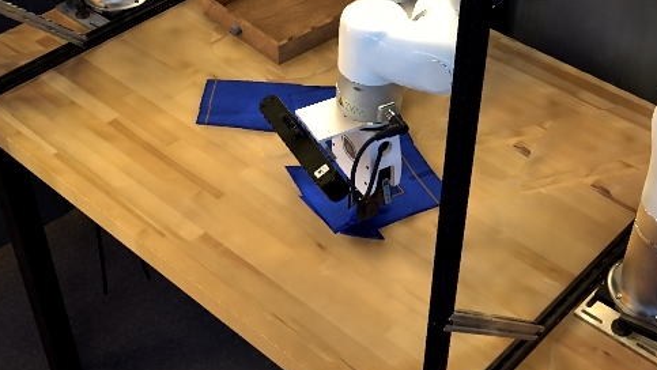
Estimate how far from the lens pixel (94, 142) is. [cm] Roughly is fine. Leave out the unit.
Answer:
152
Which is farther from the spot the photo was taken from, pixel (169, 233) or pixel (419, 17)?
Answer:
pixel (169, 233)
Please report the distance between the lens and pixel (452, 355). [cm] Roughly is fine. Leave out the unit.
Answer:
121
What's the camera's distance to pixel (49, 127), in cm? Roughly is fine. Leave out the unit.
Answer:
155
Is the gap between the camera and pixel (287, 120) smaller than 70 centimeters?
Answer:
No.
